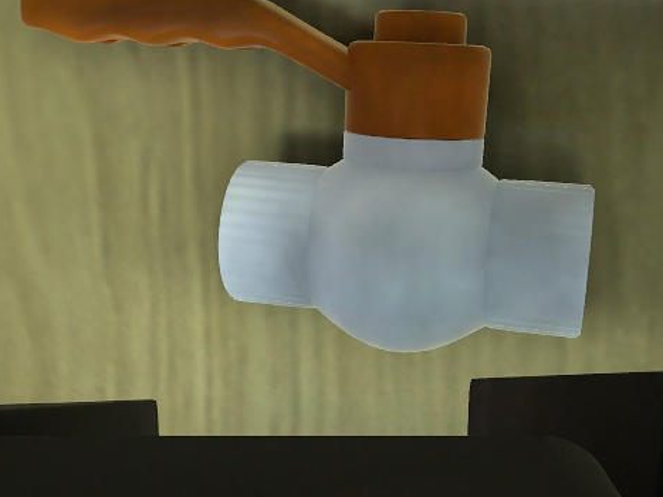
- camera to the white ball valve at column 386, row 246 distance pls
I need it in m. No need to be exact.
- The estimated depth of the white ball valve at column 386, row 246 from the camera is 0.17m.
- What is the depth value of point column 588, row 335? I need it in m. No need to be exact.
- Measured from the camera, point column 588, row 335 is 0.22m away.
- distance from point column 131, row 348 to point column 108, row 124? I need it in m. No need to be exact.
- Point column 131, row 348 and point column 108, row 124 sit about 0.06m from each other.
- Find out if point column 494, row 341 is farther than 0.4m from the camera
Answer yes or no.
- no
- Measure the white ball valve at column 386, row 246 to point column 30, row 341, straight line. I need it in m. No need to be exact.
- As the crow flies, the white ball valve at column 386, row 246 to point column 30, row 341 is 0.12m.
